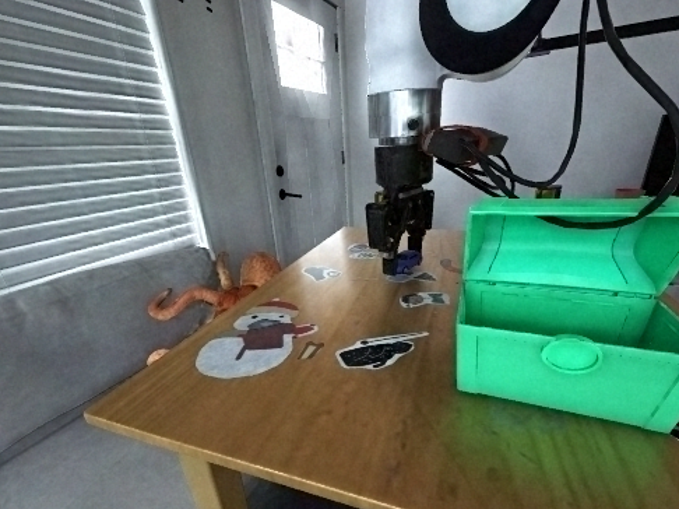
How much larger is the depth of point (46,476) than that of point (559,327), in inches?
19.4 inches
How much larger is the depth of point (633,228) than that of point (569,457), in inches?
2.4 inches
How much larger is the depth of point (224,235) than that of point (456,232), in inches?
39.3 inches
How far away from the viewer does point (242,51) sit, in inches?
66.1 inches
Any idea how far point (559,327) is from point (224,235), in inches?
63.4 inches
